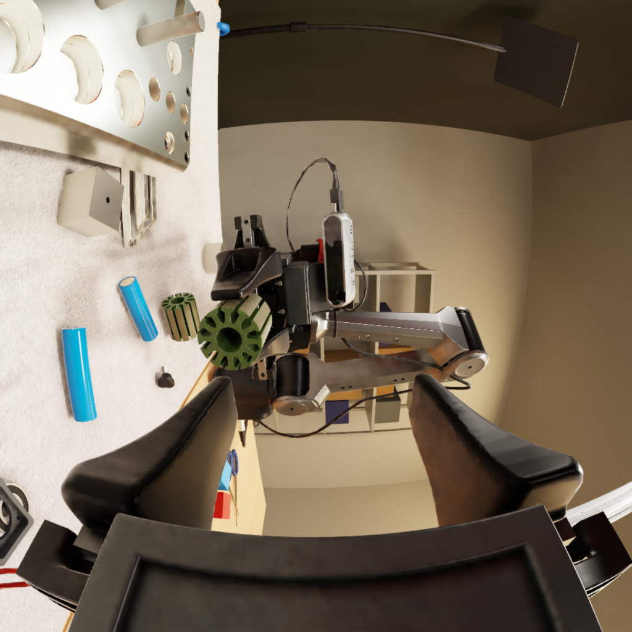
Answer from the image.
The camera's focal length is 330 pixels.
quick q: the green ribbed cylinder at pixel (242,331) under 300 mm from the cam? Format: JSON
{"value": true}
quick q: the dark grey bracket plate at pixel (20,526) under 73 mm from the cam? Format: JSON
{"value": false}
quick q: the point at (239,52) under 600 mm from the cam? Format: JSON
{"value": false}
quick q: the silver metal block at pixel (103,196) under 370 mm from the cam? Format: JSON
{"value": true}
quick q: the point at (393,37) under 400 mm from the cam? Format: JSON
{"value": false}
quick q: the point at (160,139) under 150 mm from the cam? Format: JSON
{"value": false}
